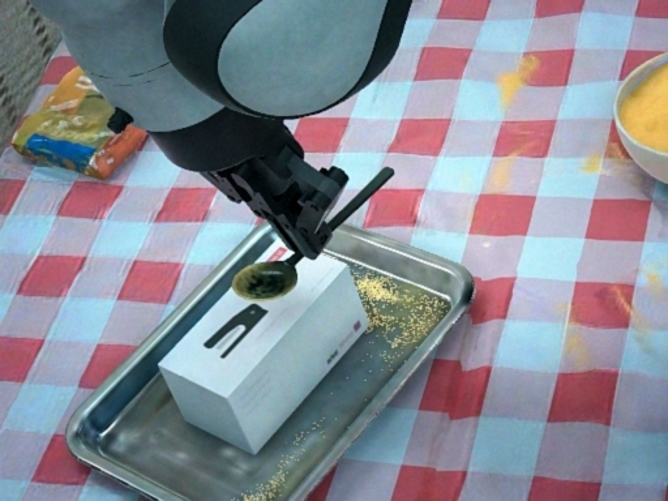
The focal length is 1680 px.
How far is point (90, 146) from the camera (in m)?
1.27
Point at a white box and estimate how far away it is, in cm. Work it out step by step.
Position in the image: (285, 354)
Endpoints: (193, 424), (337, 261)
Size in pixels = √((337 − 193)² + (424 − 261)²) = 217 px
Physical size ≈ 13.8 cm
Distance = focal length × physical size / size in pixels = 1680 × 13.8 / 217 = 106.8 cm
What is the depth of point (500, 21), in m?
1.32
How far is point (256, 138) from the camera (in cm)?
87.8
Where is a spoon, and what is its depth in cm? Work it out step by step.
Position in the image: (257, 288)
Endpoints: (234, 290), (297, 271)
Size in pixels = √((297 − 234)² + (290 − 271)²) = 66 px
Physical size ≈ 3.9 cm
Distance = focal length × physical size / size in pixels = 1680 × 3.9 / 66 = 99.3 cm
